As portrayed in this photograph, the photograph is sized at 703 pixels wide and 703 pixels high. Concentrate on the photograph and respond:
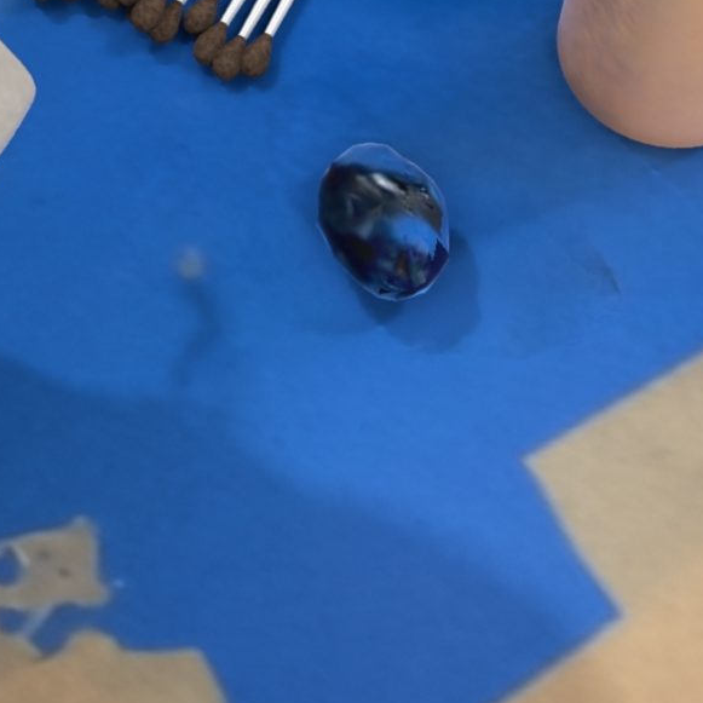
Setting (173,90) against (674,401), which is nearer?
(674,401)

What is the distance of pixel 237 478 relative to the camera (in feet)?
1.950

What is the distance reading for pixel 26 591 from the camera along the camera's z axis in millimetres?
583

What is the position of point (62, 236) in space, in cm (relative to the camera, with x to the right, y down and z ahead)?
(-11.6, -4.6, 62.3)

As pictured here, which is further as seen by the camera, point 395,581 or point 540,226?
point 540,226

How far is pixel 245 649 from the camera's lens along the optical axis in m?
0.576

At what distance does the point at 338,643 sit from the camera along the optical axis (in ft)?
1.889

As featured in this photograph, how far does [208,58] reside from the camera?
636mm

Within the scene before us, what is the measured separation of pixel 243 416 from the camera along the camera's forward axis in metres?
0.601

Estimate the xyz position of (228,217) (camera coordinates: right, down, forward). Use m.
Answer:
(-0.050, -0.054, 0.625)

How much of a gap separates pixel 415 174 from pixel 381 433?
0.100 m

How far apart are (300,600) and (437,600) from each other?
0.051 meters

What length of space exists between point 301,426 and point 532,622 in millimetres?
115

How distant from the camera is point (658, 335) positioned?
608 mm

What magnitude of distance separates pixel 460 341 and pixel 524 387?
0.102ft

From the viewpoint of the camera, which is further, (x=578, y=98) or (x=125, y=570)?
(x=578, y=98)

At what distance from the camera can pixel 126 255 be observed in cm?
62.1

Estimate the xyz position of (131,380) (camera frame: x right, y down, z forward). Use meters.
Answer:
(-0.086, 0.011, 0.606)

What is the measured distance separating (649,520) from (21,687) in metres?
0.243

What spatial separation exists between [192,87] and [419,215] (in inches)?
4.86

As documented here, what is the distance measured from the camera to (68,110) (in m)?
0.639
